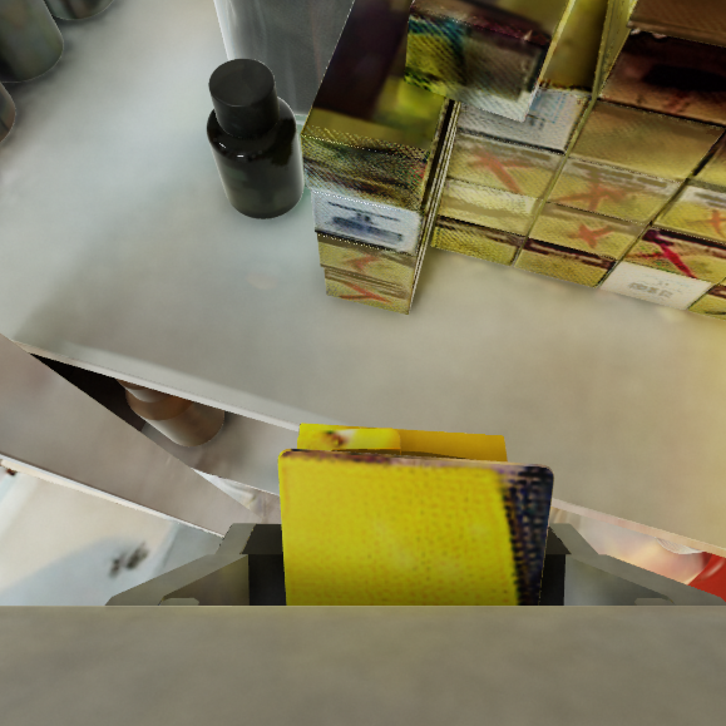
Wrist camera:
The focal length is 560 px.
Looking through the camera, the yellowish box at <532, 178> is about 246 mm away.
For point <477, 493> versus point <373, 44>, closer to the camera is point <477, 493>.
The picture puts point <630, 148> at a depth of 217 mm.
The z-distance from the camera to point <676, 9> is 166 mm.
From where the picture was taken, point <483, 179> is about 255 mm away.
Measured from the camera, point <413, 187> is 204 mm away.
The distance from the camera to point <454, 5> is 177 mm.
